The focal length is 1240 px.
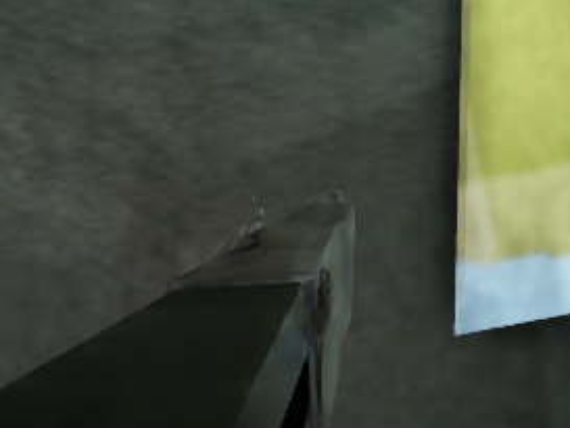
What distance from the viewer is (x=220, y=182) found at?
0.187m

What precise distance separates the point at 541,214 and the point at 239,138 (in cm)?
4.7

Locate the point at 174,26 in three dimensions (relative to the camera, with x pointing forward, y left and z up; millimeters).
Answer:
(185, 16, 28)

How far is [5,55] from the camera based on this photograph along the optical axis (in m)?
0.189

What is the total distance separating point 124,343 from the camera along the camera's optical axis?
103 mm

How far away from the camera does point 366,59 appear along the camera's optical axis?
7.12 inches

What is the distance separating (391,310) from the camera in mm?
186

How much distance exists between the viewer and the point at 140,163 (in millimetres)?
189

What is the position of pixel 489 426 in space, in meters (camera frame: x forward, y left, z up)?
(0.186, -0.031, -0.032)

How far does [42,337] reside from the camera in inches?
7.68

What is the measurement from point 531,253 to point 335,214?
0.045m

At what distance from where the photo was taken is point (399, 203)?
0.183 m

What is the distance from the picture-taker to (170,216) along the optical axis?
0.189 m

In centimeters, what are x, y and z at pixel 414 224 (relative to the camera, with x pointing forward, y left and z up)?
(18.3, -1.9, -0.2)
